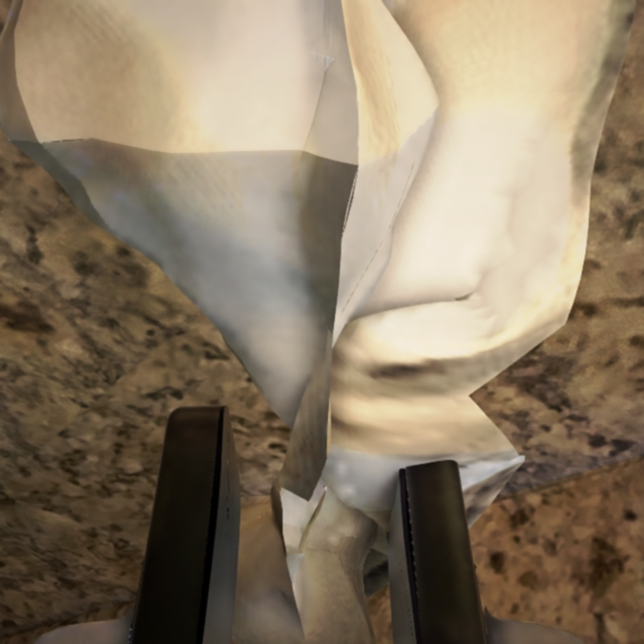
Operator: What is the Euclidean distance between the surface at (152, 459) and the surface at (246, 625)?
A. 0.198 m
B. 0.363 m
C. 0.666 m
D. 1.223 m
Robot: A.
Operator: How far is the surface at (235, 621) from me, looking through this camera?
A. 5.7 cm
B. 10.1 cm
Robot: B.
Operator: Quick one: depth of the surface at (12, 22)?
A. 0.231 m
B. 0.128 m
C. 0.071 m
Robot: C.
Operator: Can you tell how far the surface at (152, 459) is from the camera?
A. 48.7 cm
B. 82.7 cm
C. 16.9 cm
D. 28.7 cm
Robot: D.
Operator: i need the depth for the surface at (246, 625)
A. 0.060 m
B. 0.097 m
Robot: B.
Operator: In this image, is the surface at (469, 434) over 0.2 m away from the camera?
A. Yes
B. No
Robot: B.
